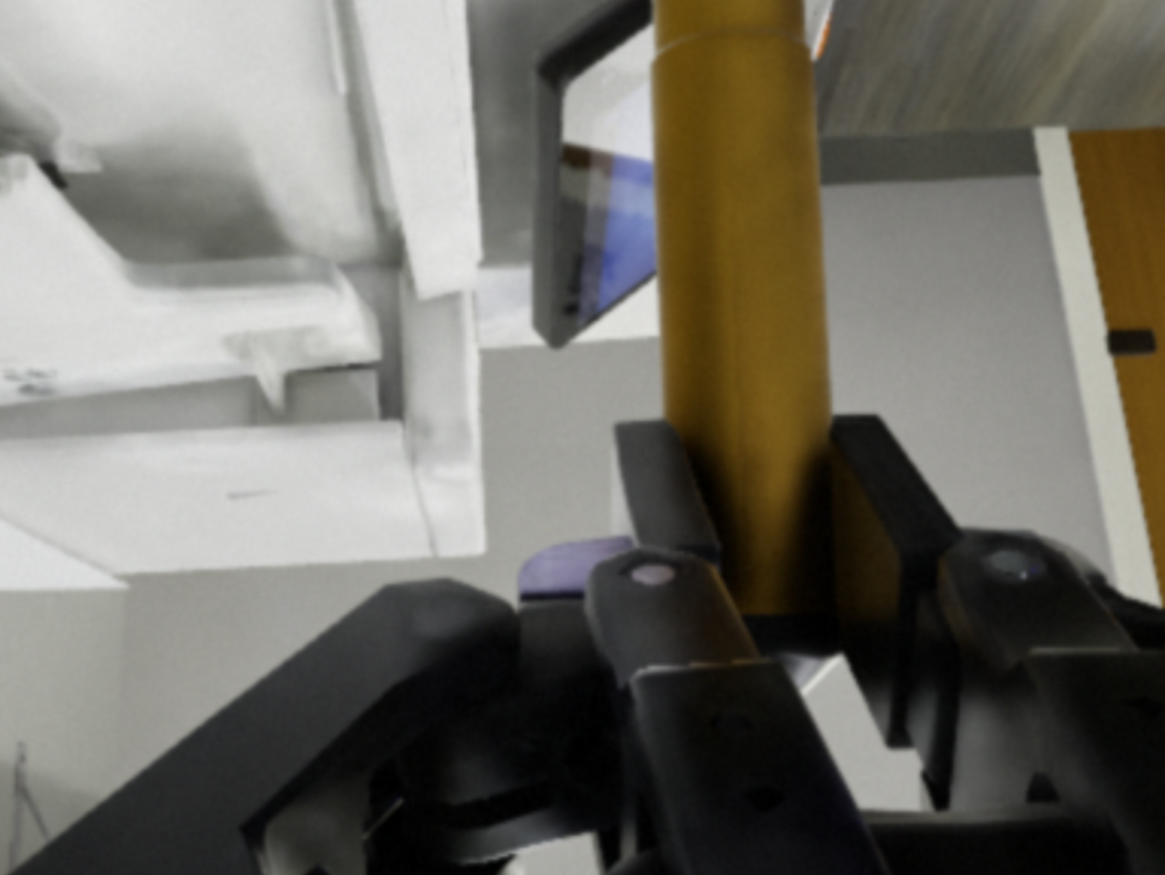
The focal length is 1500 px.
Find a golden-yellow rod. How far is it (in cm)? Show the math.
Position in the image: (767, 298)
Edge pixels: (651, 115), (816, 111)
Span in the image = √((816 − 651)² + (115 − 111)²) = 165 px
Actual span ≈ 1.9 cm
Depth = focal length × actual span ÷ span in the image = 1500 × 1.9 ÷ 165 = 17.3 cm
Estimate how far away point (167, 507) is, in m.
0.785
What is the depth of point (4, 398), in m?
0.733
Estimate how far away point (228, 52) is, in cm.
61.1
